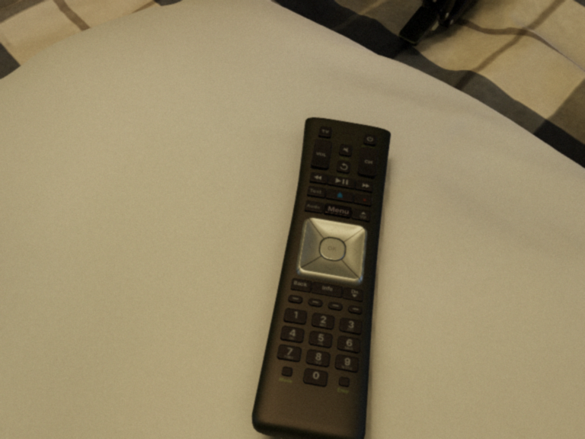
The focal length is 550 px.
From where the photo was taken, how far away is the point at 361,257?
27.3 centimetres

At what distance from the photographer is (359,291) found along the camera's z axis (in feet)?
0.867

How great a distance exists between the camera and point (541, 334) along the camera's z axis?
281mm

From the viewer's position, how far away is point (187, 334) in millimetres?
288

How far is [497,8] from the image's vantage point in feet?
1.864

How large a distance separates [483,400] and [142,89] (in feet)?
0.947

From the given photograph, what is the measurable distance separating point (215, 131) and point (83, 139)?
0.090 m

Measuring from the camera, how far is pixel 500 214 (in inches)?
13.32

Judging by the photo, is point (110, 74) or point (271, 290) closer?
point (271, 290)

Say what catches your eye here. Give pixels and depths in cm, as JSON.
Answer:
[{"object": "black remote control", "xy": [340, 181], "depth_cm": 30.0}]

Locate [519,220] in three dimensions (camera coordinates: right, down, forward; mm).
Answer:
(140, 1, 337)

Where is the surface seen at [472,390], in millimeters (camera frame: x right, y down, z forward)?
(86, 82, 261)

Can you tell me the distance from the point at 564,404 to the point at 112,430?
227mm

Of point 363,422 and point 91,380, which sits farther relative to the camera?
point 91,380

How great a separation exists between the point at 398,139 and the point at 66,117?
0.743 feet

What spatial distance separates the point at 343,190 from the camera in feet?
0.978

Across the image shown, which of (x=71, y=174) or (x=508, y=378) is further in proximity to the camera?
(x=71, y=174)

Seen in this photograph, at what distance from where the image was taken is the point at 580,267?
1.021 ft
